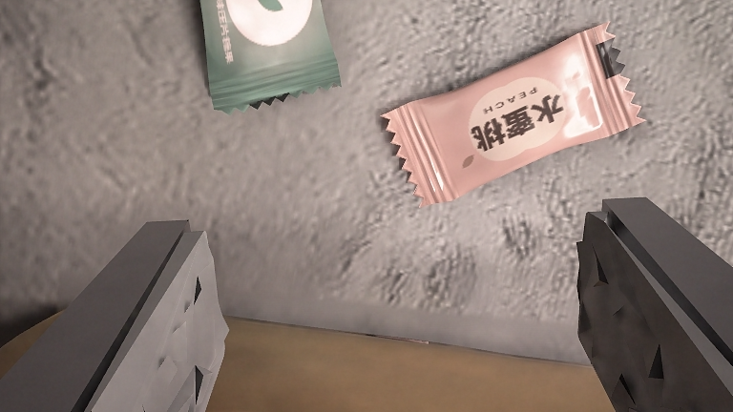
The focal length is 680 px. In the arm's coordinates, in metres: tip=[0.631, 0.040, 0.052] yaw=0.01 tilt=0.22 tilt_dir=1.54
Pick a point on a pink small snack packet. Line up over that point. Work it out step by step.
Pink small snack packet: pixel (463, 139)
Going straight down, the gripper lands at: (384, 181)
Gap right in the picture ~ 0.017 m
Gap up in the picture ~ 0.009 m
Picture right, in the arm's axes = (cos(yaw), sin(yaw)) = (cos(0.01), sin(0.01)) = (1.000, 0.010)
Picture up, in the arm's axes = (-sin(yaw), cos(yaw)) = (-0.010, 1.000)
Move = gap right * picture right + gap up * picture up = 0.017 * (1.000, 0.010) + 0.009 * (-0.010, 1.000) = (0.017, 0.009) m
Target = tip + move = (0.631, 0.040) + (0.017, 0.009) = (0.648, 0.049) m
Distance to move = sqrt(0.017**2 + 0.009**2) = 0.019 m
Lined up before moving (within 0.02 m)? 0.019 < 0.02, so yes
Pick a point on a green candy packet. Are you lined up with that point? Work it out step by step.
Green candy packet: pixel (277, 59)
Going straight down, the gripper lands at: (384, 181)
Gap right in the picture ~ -0.022 m
Gap up in the picture ~ 0.027 m
Picture right, in the arm's axes = (cos(yaw), sin(yaw)) = (cos(0.01), sin(0.01)) = (1.000, 0.010)
Picture up, in the arm's axes = (-sin(yaw), cos(yaw)) = (-0.010, 1.000)
Move = gap right * picture right + gap up * picture up = -0.022 * (1.000, 0.010) + 0.027 * (-0.010, 1.000) = (-0.022, 0.027) m
Target = tip + move = (0.631, 0.040) + (-0.022, 0.027) = (0.609, 0.067) m
Distance to move = sqrt((-0.022)**2 + 0.027**2) = 0.035 m
Lined up (within 0.02 m)? 0.035 >= 0.02, so no
